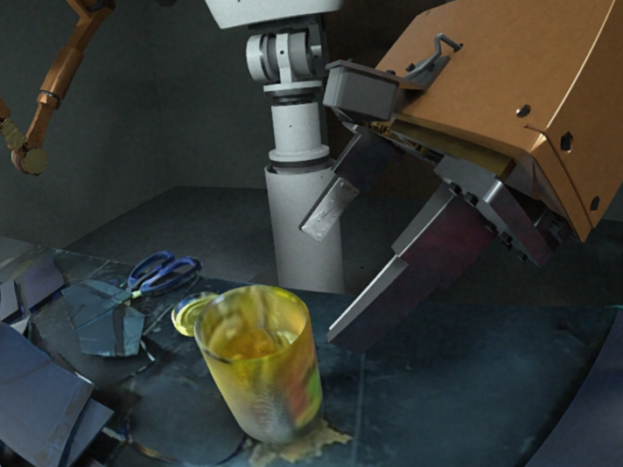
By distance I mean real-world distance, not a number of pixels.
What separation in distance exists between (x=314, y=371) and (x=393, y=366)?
0.307 ft

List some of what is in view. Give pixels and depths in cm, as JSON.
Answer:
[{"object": "blue scissors", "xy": [171, 263], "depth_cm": 37.7}, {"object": "grey strip", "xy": [14, 311], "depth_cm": 28.2}, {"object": "open yellow jar", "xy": [240, 340], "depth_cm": 18.9}]

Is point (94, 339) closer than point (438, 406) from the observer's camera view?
No

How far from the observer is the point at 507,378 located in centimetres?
19.6

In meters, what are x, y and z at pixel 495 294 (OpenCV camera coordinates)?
(0.887, 0.293, 1.335)

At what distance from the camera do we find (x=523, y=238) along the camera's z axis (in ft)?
0.234

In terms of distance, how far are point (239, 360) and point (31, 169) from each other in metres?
0.660

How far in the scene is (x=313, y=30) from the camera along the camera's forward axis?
509mm

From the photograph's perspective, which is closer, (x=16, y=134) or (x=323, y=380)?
(x=323, y=380)

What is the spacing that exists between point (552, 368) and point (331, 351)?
191 mm

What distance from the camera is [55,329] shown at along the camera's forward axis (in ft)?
0.903

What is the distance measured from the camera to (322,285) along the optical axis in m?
0.754

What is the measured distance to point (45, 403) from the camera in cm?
12.9

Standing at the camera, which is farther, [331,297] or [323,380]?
[331,297]

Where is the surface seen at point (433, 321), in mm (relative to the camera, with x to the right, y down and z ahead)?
(111, 80, 268)

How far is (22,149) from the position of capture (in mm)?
430

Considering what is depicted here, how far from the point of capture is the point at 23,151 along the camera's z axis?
17.64 inches

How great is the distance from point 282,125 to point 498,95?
1.943 feet
